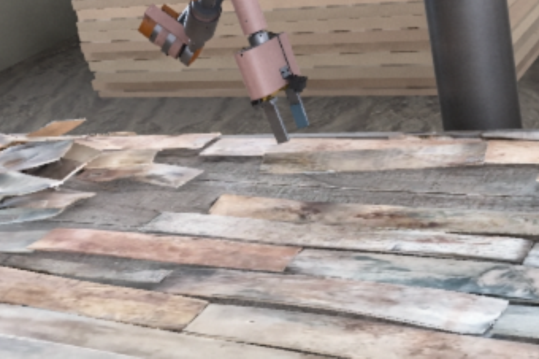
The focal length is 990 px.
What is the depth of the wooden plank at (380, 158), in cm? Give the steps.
Actual size ≈ 42.4 cm
Opposite edges: (260, 165), (486, 153)
Size in pixels = sqrt((486 - 260)^2 + (165 - 153)^2) = 226 px
Depth = focal length * actual size / size in pixels = 990 * 42.4 / 226 = 185.7 cm
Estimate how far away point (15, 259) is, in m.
1.669
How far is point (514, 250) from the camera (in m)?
1.384
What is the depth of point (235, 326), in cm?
133.4
